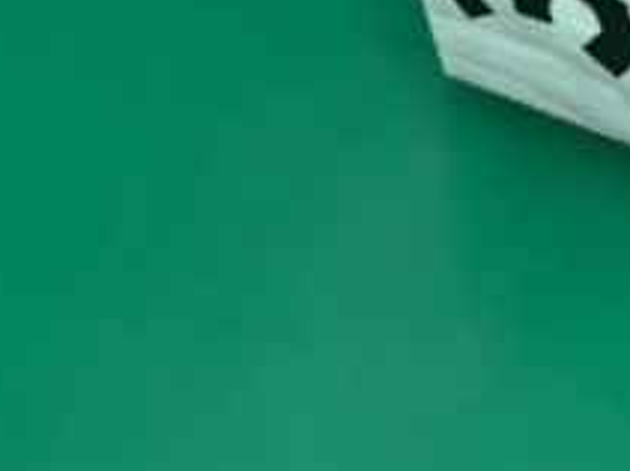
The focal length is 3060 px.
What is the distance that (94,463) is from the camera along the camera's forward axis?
241 mm

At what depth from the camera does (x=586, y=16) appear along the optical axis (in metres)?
0.237

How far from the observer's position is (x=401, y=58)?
26.1cm

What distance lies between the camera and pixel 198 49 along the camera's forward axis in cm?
26.7

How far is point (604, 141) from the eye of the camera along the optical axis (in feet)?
0.819

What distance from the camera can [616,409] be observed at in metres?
0.233

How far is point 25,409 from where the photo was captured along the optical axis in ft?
0.808

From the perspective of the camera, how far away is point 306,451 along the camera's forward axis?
23.7cm

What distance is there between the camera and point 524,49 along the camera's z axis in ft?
0.808
